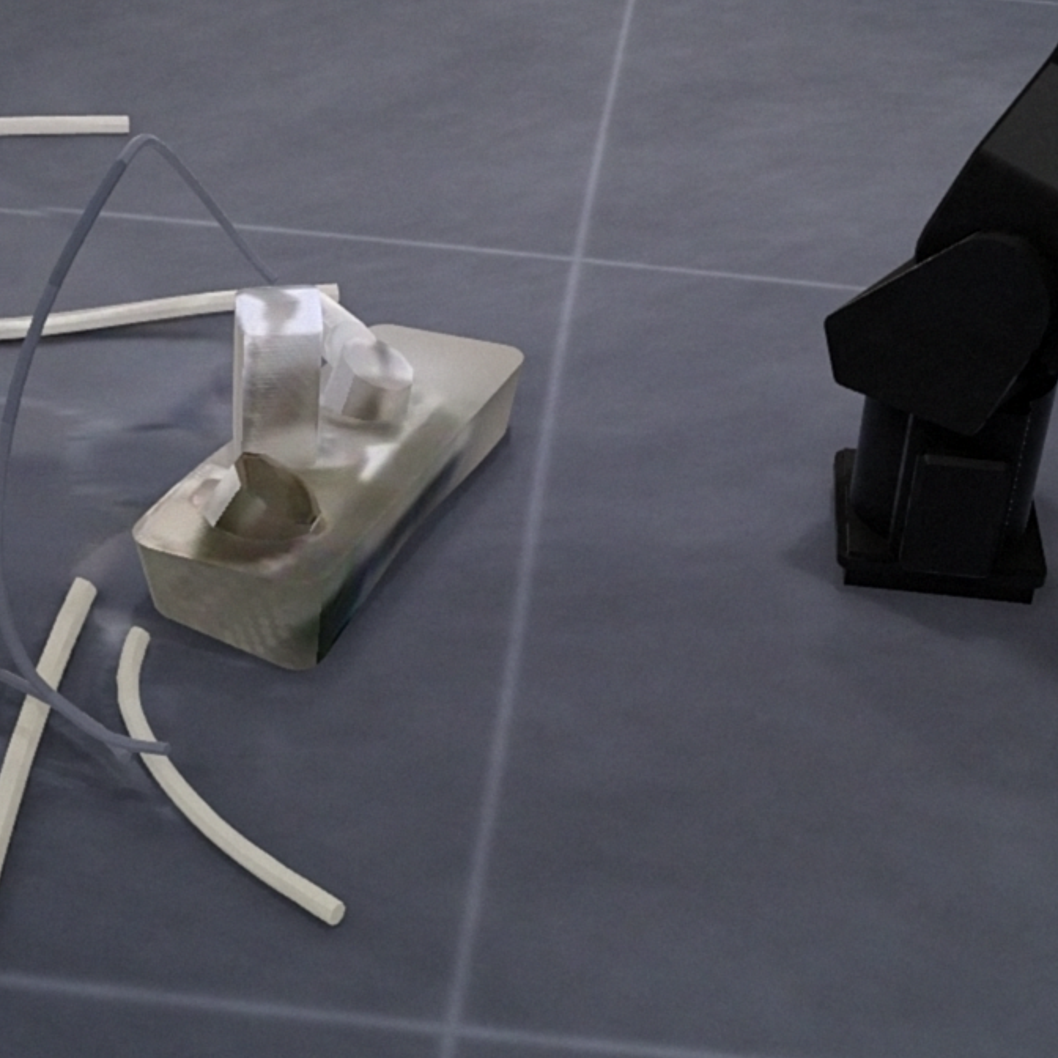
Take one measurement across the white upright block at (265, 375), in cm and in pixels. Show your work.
Real span ≈ 2.5 cm
Endpoints: (233, 375), (320, 377)
Span in pixels = √((320 - 233)² + (377 - 375)²) = 87 px
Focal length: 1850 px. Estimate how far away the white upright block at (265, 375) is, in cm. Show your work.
Depth = focal length · real span / span in pixels = 1850 · 2.5 / 87 = 53.2 cm
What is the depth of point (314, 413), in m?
0.549
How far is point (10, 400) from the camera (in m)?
0.467
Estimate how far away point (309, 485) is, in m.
0.551
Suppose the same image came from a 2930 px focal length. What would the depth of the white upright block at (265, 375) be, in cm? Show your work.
Depth = focal length · real span / span in pixels = 2930 · 2.5 / 87 = 84.2 cm
